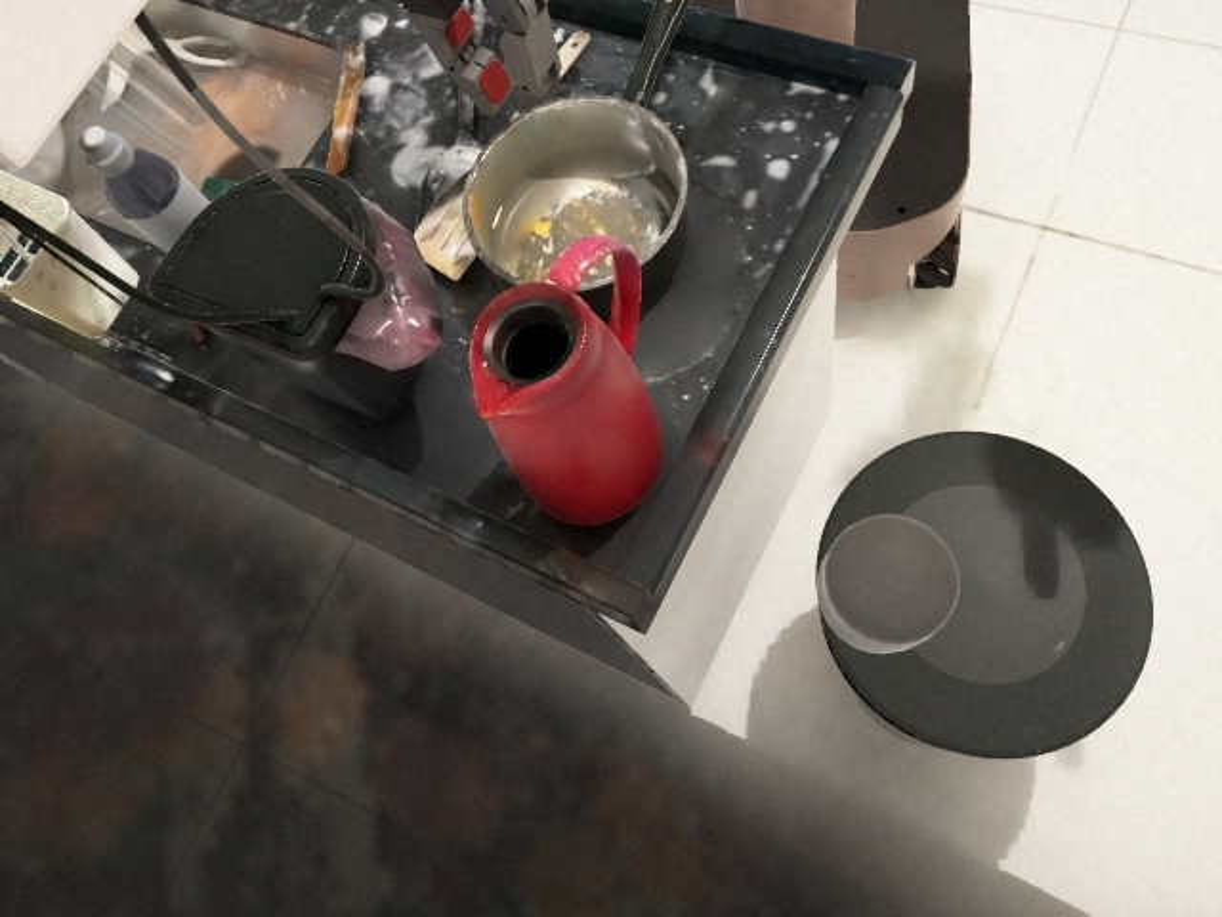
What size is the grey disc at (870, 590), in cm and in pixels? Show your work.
Actual span ~ 6.5 cm
Opposite edges: (824, 614), (950, 551)
Span in the image = sqrt((950 - 824)**2 + (614 - 551)**2) = 141 px
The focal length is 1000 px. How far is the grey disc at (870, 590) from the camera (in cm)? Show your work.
Depth = focal length * actual span / span in the image = 1000 * 6.5 / 141 = 46.1 cm
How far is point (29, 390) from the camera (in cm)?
189.1
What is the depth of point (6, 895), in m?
1.555
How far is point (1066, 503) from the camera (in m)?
1.077
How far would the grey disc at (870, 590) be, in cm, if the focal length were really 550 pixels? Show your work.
Depth = focal length * actual span / span in the image = 550 * 6.5 / 141 = 25.4 cm
